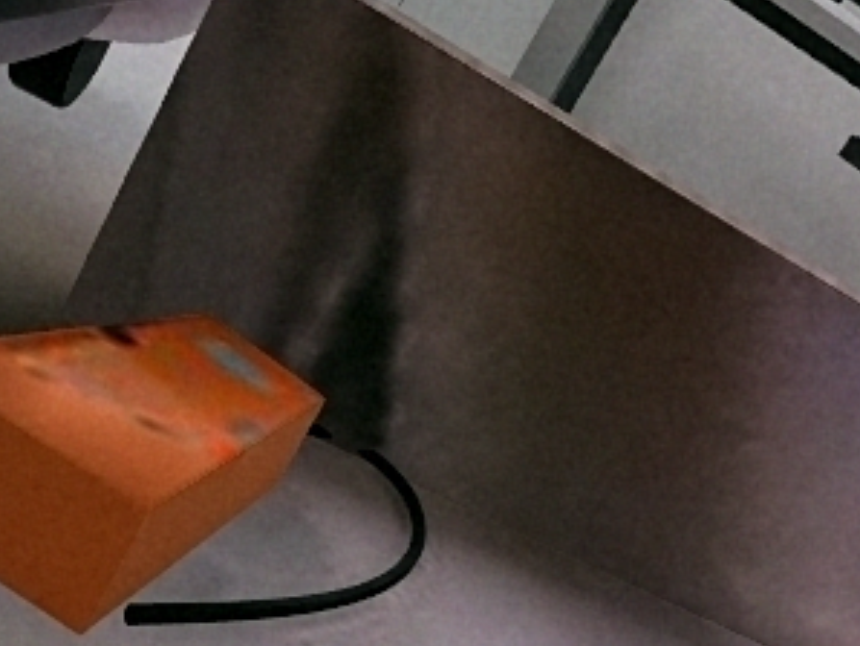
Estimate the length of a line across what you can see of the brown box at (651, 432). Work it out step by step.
True size ≈ 22.1 cm
Edges: (585, 565), (754, 227)
Apparent size = sqrt((754 - 585)^2 + (565 - 227)^2) = 378 px
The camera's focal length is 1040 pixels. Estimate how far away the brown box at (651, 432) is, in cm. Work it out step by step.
Distance from the camera = focal length * true size / apparent size = 1040 * 22.1 / 378 = 60.8 cm
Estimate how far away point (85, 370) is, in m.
0.385
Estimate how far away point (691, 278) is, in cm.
56.7
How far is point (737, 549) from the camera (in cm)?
63.4
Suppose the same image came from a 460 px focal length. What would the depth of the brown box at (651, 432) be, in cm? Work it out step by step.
Distance from the camera = focal length * true size / apparent size = 460 * 22.1 / 378 = 26.9 cm
